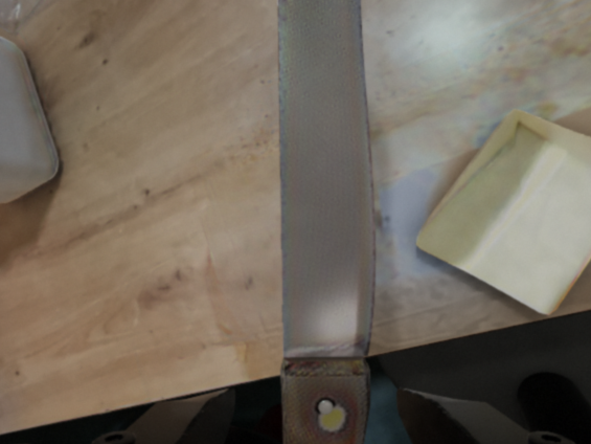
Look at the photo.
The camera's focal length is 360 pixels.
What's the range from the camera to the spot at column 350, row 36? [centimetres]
roughly 10.7 cm
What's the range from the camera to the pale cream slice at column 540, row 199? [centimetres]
roughly 22.6 cm
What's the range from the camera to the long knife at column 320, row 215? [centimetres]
roughly 10.9 cm
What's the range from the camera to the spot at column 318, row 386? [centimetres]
roughly 10.6 cm
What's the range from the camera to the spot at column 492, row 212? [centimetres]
roughly 23.7 cm
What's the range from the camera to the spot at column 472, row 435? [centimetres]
roughly 6.8 cm
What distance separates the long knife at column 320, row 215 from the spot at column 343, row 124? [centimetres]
roughly 2.8 cm
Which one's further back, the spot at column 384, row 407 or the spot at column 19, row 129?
the spot at column 384, row 407
